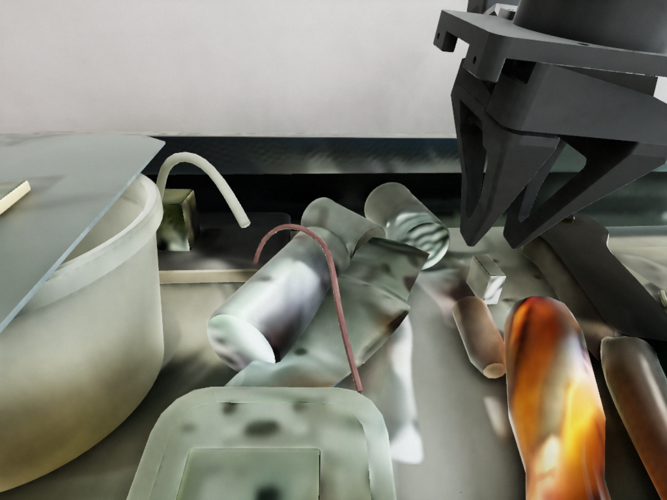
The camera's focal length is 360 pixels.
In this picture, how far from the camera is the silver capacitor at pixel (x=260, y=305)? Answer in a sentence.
The scene depth at the silver capacitor at pixel (x=260, y=305) is 14.7 centimetres.
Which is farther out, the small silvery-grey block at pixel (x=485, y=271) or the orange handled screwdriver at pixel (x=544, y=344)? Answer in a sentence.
Between the orange handled screwdriver at pixel (x=544, y=344) and the small silvery-grey block at pixel (x=485, y=271), the one that lies farther from the camera is the small silvery-grey block.
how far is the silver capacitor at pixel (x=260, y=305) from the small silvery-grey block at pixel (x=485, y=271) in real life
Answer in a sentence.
The distance of the small silvery-grey block at pixel (x=485, y=271) from the silver capacitor at pixel (x=260, y=305) is about 12.9 centimetres.
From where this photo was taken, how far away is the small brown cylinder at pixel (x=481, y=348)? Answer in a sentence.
The distance from the camera to the small brown cylinder at pixel (x=481, y=348) comes out to 16.1 centimetres.
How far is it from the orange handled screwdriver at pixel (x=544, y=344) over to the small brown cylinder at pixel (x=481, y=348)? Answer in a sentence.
As the crow flies, the orange handled screwdriver at pixel (x=544, y=344) to the small brown cylinder at pixel (x=481, y=348) is 2.6 centimetres.
